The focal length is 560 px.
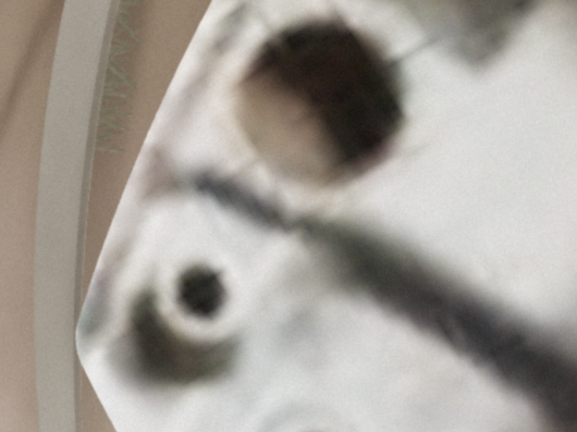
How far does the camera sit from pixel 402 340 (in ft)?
0.245

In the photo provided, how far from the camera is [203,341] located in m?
0.081

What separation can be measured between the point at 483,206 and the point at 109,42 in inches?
2.86

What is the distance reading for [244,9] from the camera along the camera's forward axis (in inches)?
2.81

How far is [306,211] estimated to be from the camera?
0.244 feet

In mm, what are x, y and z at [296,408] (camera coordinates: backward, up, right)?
(-80, -28, 1)

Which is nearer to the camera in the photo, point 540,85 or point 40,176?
point 540,85

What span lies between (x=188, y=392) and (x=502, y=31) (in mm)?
68

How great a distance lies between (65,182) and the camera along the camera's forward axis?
0.337 ft

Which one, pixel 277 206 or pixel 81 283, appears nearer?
pixel 277 206

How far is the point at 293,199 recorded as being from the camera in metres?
0.074

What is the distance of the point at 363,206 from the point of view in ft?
0.239

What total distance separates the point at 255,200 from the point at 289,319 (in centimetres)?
1.7

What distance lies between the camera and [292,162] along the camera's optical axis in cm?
7.4

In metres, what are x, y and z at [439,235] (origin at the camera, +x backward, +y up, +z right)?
(-0.071, -0.002, 0.020)

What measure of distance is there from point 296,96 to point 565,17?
3.6cm
